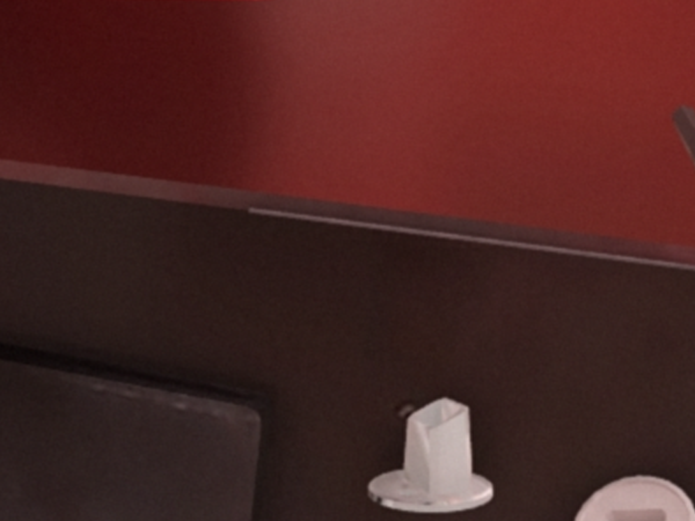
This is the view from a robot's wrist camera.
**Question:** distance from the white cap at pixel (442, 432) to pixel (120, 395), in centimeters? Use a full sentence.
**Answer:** Pixel (120, 395) lies at a distance from the white cap at pixel (442, 432) of about 9.6 centimeters.

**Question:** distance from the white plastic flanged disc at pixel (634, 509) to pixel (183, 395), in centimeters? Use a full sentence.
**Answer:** Pixel (183, 395) lies at a distance from the white plastic flanged disc at pixel (634, 509) of about 12.9 centimeters.

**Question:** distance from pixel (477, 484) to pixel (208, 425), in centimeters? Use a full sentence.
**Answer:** Pixel (208, 425) lies at a distance from pixel (477, 484) of about 7.9 centimeters.

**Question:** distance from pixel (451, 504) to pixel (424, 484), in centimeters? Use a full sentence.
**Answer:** Pixel (424, 484) lies at a distance from pixel (451, 504) of about 1.2 centimeters.

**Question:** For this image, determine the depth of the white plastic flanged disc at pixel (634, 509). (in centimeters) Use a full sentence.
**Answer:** The z-distance from the camera to the white plastic flanged disc at pixel (634, 509) is 21.9 centimeters.

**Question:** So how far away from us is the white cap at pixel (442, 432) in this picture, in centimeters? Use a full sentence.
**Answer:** The white cap at pixel (442, 432) appears at a camera distance of 21.8 centimeters.

